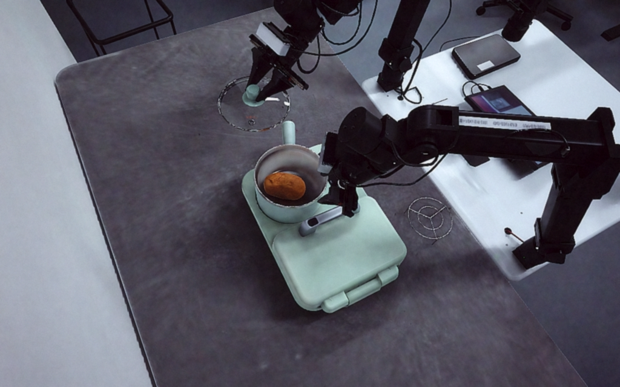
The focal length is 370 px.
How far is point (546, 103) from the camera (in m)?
1.120
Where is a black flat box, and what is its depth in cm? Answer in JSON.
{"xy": [478, 54], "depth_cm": 117.5}
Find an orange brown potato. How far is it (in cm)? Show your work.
Pixel: (284, 182)
Endpoints: (263, 183), (305, 188)
Apparent span = sqrt((305 - 263)^2 + (188 - 183)^2) = 42 px
Real span ≈ 9.4 cm
Depth = focal length * real span / apparent span = 370 * 9.4 / 42 = 82.8 cm
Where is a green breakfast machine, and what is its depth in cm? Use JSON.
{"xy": [329, 274], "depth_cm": 74.8}
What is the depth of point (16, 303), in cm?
39.4
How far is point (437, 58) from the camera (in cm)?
118.9
